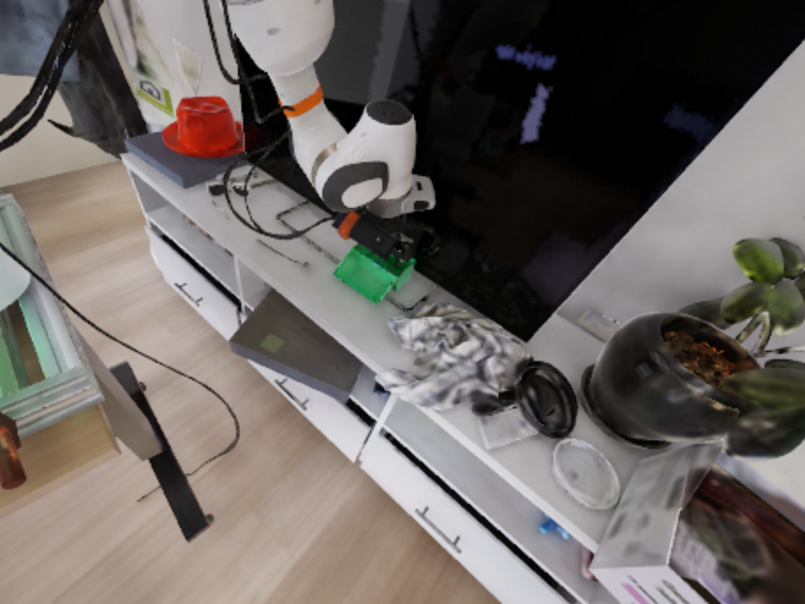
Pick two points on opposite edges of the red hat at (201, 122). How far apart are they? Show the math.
Real size ≈ 19.5 cm
Opposite edges: (200, 97), (204, 158)
Size in pixels = √((204 - 200)² + (158 - 97)²) = 61 px
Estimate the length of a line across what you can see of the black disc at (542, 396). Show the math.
Real size ≈ 13.5 cm
Opposite edges: (519, 377), (575, 424)
Size in pixels = √((575 - 519)² + (424 - 377)²) = 73 px
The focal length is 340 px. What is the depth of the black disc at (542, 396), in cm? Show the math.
Depth = focal length · real size / size in pixels = 340 · 13.5 / 73 = 62.9 cm
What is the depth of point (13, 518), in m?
0.899
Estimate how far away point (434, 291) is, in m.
0.836
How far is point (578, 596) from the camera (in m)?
0.658
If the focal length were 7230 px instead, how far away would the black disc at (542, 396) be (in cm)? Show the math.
Depth = focal length · real size / size in pixels = 7230 · 13.5 / 73 = 1337.1 cm
